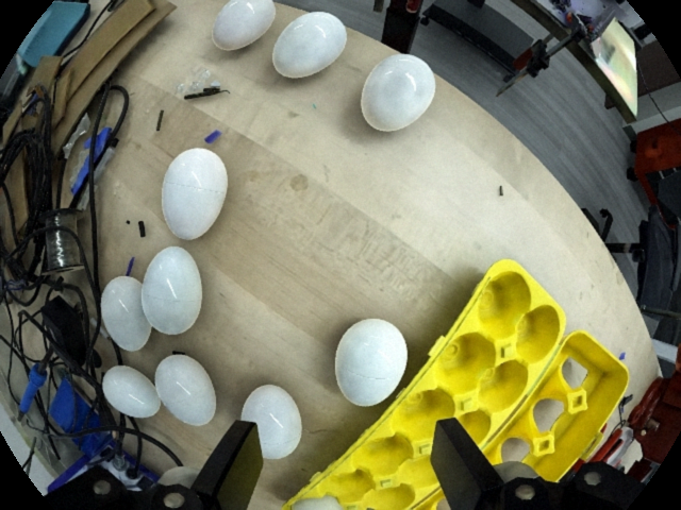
Q: Quick one: depth of the white egg near <182, 304>? I need it in inches. Roughly is fine.
A: Roughly 6 inches.
Q: Depth-wise, which is further back, the point at <513, 125> or the solder wire spool near <65, 253>?
A: Probably the point at <513, 125>.
Q: Is the gap between the camera and the yellow egg tray near <497, 385> smaller than 5 inches? Answer yes or no.
A: No.
Q: Find the distance between the point at <371, 210> and the camera. I need it in inches. Roughly is fine.
A: Roughly 7 inches.
Q: Report the depth value at the point at <138, 378>. I need it in inches. Roughly is fine.
A: 7 inches or so.
